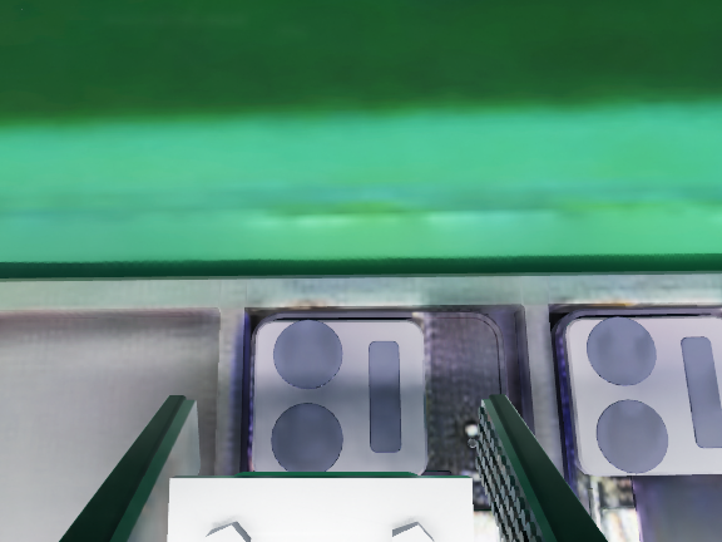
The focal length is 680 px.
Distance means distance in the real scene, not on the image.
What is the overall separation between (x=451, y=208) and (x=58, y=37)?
167 mm

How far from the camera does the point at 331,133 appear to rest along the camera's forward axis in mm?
255

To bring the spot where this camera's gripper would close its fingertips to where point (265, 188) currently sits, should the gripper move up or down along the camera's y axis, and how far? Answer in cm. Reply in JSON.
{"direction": "up", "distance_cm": 7.0}

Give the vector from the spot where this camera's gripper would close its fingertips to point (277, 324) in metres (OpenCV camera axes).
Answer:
(-0.018, -0.024, 0.011)

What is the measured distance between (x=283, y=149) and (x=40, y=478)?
13.7 centimetres

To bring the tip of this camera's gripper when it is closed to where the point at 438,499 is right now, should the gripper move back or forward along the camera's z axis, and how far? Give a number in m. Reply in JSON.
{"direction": "back", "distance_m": 0.131}

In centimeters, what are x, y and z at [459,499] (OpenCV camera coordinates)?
(0.9, 2.0, 6.1)

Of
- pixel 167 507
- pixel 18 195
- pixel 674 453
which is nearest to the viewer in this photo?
pixel 167 507

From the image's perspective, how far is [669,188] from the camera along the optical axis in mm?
252

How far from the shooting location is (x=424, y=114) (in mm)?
258

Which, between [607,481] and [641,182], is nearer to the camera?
[607,481]

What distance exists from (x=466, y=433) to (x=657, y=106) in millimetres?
150

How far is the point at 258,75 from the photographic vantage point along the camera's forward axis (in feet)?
0.86

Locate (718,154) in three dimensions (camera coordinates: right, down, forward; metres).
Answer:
(0.133, -0.043, 0.256)

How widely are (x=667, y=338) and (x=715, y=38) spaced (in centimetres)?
13.8

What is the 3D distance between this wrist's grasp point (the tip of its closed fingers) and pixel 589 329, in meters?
0.08

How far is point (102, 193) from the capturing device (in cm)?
24.7

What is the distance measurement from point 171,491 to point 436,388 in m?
0.15

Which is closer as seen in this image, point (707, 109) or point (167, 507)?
point (167, 507)

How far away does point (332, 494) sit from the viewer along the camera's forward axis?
0.06 m

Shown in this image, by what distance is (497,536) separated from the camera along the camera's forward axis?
0.19 meters

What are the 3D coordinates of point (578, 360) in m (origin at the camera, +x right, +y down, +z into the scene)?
(0.064, 0.026, 0.201)

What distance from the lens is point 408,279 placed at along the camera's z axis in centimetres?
21.0

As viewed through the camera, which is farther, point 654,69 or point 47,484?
point 654,69

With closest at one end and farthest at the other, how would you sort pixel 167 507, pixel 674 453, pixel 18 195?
pixel 167 507 → pixel 674 453 → pixel 18 195

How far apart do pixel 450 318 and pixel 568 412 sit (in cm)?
4.4

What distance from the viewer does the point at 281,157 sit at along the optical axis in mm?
252
